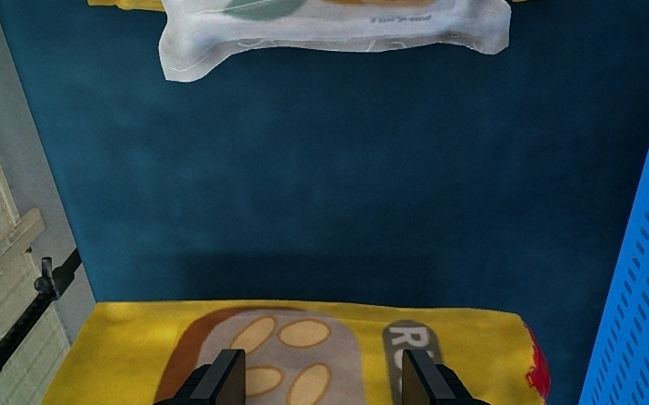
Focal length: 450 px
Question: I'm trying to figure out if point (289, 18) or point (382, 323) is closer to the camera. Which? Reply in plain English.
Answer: Of point (289, 18) and point (382, 323), nearest the camera position is point (289, 18).

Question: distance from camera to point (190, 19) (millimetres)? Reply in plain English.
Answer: Judging by eye, point (190, 19) is 109 millimetres from the camera.

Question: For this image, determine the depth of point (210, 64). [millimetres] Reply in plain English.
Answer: Point (210, 64) is at a depth of 125 millimetres.

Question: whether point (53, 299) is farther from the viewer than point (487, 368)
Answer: yep

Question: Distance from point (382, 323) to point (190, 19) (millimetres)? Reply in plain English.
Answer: Between point (190, 19) and point (382, 323), the distance is 127 millimetres.

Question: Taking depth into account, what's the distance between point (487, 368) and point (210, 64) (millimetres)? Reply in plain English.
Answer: The 3D distance between point (487, 368) and point (210, 64) comes to 135 millimetres.

